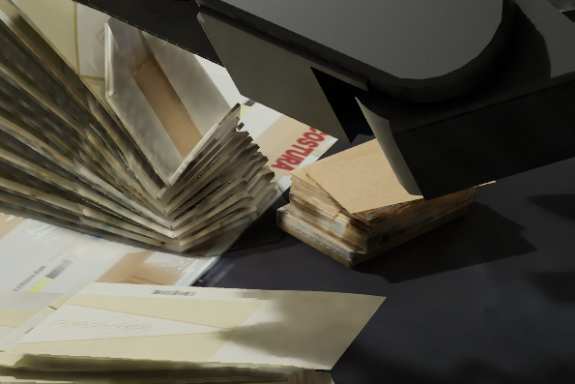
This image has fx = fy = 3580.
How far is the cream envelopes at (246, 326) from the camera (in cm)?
200.7
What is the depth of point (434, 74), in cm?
172.4
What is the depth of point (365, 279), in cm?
221.2
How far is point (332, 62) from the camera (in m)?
1.757
